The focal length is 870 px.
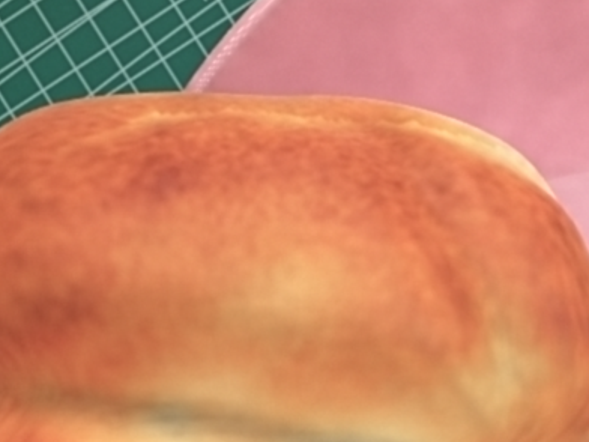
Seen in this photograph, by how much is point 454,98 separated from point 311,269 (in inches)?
5.22

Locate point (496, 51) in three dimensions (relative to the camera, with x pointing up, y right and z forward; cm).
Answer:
(3.5, 4.2, 17.7)

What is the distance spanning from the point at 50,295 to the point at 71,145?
0.012 m

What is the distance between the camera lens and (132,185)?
6.1 cm

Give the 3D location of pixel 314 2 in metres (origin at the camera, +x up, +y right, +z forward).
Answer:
(0.033, 0.003, 0.132)

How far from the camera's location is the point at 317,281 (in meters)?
0.060

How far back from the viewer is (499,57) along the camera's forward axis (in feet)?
0.588

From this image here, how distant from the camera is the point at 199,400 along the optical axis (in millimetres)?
66

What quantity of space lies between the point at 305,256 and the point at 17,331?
2.1 cm

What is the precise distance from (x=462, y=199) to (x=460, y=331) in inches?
0.40

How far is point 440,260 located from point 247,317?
0.014 m

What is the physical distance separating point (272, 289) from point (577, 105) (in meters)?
0.153

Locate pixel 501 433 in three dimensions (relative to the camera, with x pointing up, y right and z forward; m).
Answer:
(-0.016, 0.015, 0.065)

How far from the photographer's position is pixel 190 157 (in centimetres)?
6.4

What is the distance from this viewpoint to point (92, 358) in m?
0.064

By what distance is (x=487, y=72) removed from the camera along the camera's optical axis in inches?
7.17

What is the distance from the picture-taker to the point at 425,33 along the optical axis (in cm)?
16.3

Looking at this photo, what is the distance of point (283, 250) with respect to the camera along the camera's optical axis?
0.198ft
